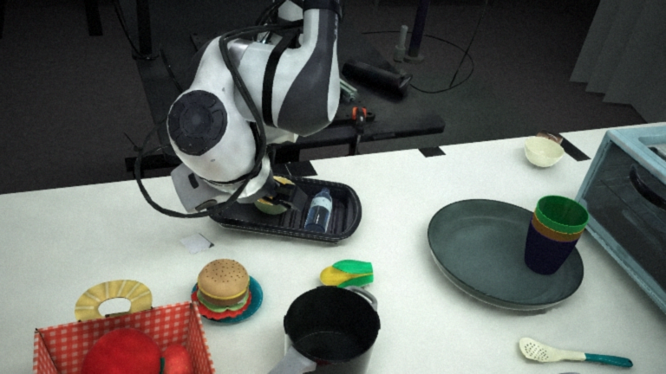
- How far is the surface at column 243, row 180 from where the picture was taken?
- ~29.5 in
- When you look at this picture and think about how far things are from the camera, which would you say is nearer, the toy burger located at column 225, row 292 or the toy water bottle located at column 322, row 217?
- The toy burger
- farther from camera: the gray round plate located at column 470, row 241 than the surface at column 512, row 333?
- Yes
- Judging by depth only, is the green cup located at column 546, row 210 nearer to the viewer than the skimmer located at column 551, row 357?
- No
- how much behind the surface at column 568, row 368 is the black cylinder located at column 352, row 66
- ~22.5 in
